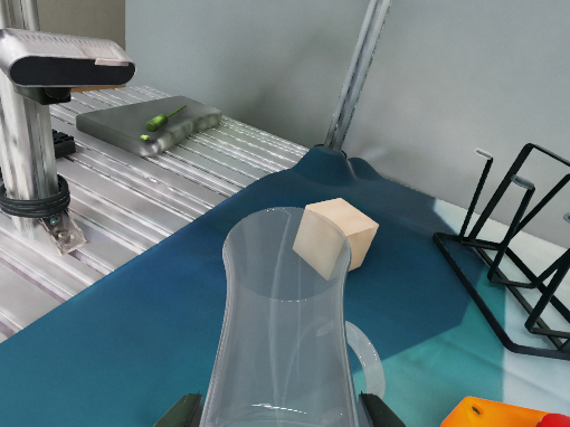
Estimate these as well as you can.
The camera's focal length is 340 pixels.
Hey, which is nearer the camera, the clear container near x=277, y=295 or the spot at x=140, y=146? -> the clear container near x=277, y=295
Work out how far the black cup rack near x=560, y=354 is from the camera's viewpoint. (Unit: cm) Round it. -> roughly 34 centimeters
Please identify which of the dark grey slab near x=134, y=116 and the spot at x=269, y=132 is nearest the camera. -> the dark grey slab near x=134, y=116
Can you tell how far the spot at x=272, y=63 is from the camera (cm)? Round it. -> roughly 71 centimeters
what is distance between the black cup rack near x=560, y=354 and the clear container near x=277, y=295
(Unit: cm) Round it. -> roughly 35 centimeters
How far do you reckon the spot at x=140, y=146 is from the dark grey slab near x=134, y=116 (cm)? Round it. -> roughly 10 centimeters
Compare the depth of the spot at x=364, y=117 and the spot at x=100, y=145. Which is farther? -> the spot at x=364, y=117
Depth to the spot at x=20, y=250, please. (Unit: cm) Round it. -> roughly 31 centimeters
